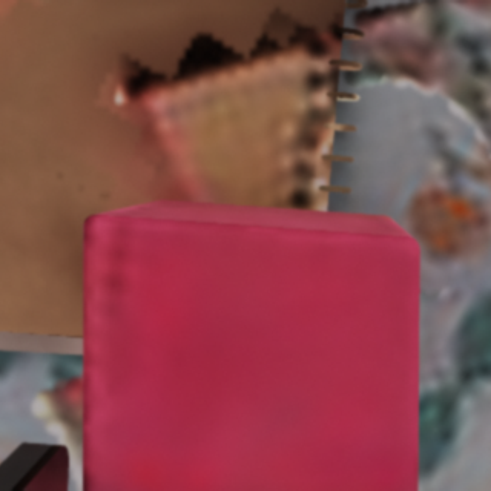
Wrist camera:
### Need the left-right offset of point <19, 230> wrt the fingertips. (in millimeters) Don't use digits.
left: eighty-seven millimetres

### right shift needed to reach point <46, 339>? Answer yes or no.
no

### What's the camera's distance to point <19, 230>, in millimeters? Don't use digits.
two hundred thirty-five millimetres

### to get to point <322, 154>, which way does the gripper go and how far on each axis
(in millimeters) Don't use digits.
right: one millimetre, up: sixty-one millimetres, forward: ninety-seven millimetres

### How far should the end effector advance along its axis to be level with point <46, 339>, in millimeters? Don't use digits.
ninety-six millimetres

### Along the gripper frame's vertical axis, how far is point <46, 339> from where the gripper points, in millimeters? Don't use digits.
up: six millimetres

